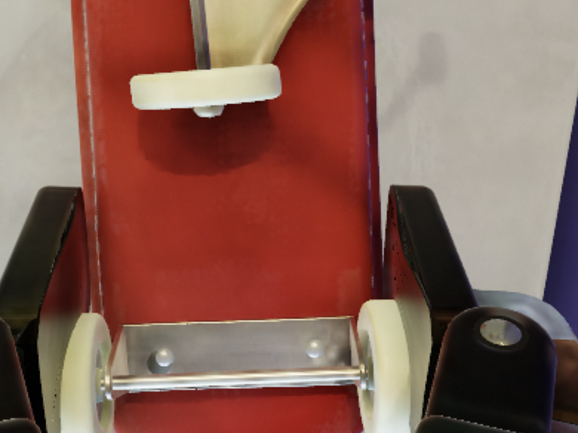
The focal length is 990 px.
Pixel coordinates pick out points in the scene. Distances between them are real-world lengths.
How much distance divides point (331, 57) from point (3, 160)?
0.09m

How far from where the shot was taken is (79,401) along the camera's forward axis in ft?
0.45

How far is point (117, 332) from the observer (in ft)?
0.51

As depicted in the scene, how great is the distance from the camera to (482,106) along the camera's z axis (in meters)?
0.26

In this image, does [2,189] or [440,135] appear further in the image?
[440,135]

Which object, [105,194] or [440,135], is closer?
[105,194]

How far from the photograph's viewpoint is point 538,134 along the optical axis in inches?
10.57

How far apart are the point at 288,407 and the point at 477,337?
0.177ft

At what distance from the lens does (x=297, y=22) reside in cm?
15.3

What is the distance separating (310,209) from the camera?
15.7 centimetres

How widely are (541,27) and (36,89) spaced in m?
0.13

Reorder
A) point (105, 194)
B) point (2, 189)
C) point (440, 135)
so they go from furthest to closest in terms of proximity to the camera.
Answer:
1. point (440, 135)
2. point (2, 189)
3. point (105, 194)

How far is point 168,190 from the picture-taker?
0.15m

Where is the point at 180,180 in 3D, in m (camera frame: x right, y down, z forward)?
(-0.017, -0.006, 0.155)

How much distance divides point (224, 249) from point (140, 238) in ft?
0.04

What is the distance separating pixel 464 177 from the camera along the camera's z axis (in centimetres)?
26.3

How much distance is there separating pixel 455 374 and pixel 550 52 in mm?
174

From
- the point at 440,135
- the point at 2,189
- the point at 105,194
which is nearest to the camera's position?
the point at 105,194

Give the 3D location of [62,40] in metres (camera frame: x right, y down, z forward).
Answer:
(-0.049, -0.038, 0.213)

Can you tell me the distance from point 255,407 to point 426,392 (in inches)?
1.65

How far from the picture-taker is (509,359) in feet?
0.36

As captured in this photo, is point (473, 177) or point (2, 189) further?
point (473, 177)

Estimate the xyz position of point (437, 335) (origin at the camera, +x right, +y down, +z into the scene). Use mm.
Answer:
(18, 14, 123)
